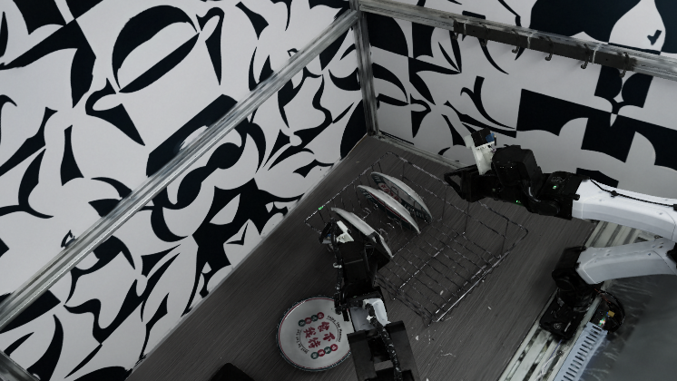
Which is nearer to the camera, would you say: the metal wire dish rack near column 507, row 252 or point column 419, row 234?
metal wire dish rack near column 507, row 252

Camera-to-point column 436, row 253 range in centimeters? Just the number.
142

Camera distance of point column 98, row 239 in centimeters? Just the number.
112

